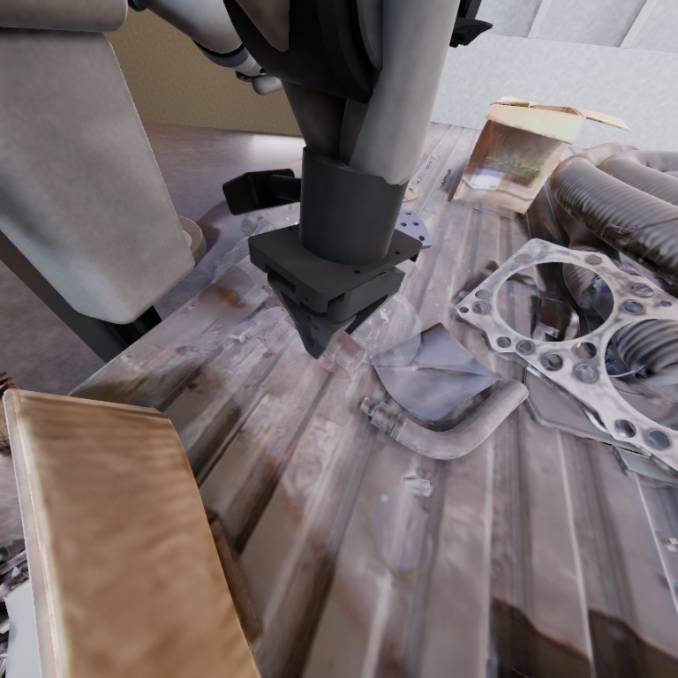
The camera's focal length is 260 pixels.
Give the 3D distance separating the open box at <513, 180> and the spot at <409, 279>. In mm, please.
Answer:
488
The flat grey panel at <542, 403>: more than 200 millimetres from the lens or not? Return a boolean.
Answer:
true
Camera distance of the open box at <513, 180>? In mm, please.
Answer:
708
